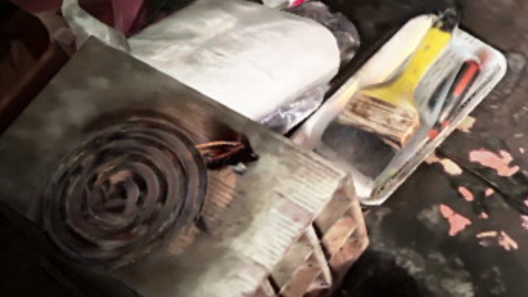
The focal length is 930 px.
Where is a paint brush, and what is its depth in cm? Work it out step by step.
Position in the image: (374, 115)
Edge pixels: (345, 160), (459, 22)
Size in the image = sqrt((459 - 345)^2 + (160 - 22)^2) = 179 px
True size: about 18.1 cm
Depth = focal length * true size / size in the image = 930 * 18.1 / 179 = 94.0 cm
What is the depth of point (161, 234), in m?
0.77
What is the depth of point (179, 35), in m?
0.98
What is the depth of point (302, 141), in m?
0.94
